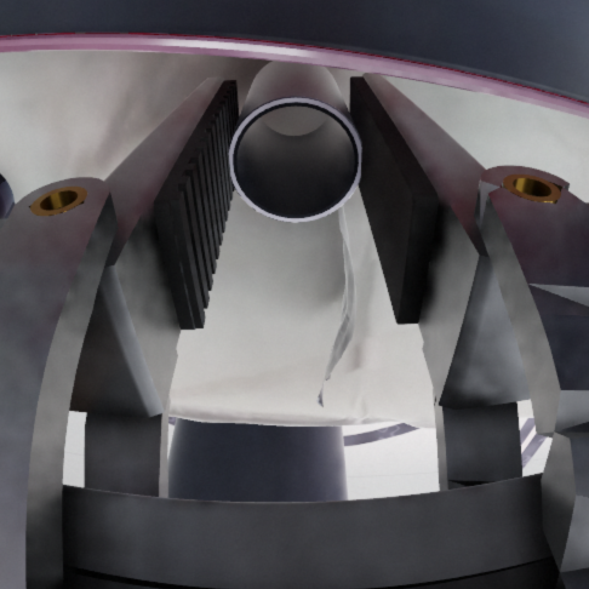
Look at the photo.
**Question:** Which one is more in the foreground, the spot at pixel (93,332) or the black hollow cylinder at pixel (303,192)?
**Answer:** the spot at pixel (93,332)

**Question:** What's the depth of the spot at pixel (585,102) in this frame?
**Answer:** 1.5 inches

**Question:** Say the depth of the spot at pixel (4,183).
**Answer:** 5.7 inches

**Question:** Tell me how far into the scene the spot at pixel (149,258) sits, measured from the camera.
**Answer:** 1.9 inches

